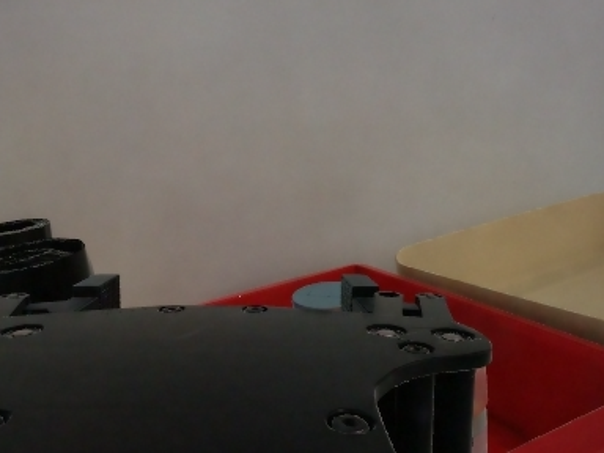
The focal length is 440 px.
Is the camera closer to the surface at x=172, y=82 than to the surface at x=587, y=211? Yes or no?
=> yes
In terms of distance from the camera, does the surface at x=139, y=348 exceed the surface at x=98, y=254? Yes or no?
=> no
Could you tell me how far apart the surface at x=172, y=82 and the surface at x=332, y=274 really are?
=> 8.2 inches
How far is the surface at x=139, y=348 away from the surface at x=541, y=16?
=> 23.2 inches
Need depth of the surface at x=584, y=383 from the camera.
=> 9.1 inches
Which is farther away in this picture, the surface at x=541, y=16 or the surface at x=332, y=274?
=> the surface at x=541, y=16
